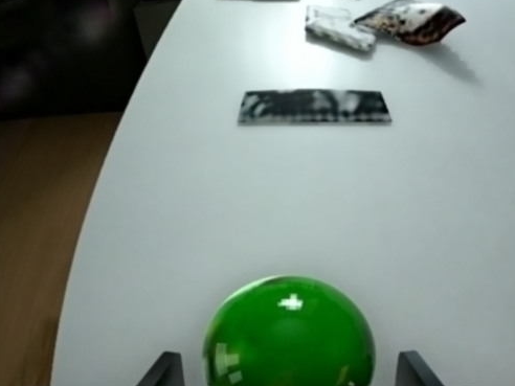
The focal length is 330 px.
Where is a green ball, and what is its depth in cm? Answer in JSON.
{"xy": [281, 376], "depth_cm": 8.8}
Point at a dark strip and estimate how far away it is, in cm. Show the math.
Location: (313, 101)
Edge pixels: (240, 105), (386, 105)
Span in pixels = 386 - 240 = 146 px
Physical span: about 11.0 cm
Depth = focal length * physical span / span in pixels = 330 * 11.0 / 146 = 24.9 cm
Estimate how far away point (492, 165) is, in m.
0.210
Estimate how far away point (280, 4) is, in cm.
37.2
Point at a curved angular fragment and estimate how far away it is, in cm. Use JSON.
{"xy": [434, 22], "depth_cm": 29.1}
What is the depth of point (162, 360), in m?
0.097
